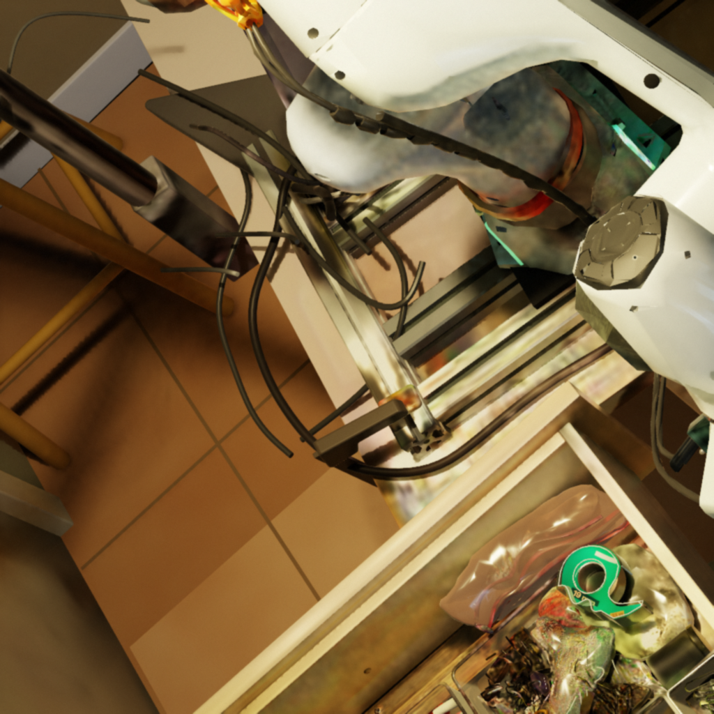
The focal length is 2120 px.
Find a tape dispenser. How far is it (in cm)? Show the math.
Location: (592, 576)
Edges: (570, 554), (638, 622)
Size in pixels = √((638 - 570)² + (622 - 554)²) = 96 px
True size ≈ 8.7 cm
Depth = focal length · true size / size in pixels = 2120 · 8.7 / 96 = 192.1 cm
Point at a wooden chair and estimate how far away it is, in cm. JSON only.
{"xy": [107, 247], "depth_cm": 295.2}
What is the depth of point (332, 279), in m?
2.075
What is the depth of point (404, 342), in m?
2.000
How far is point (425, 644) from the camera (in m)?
1.968
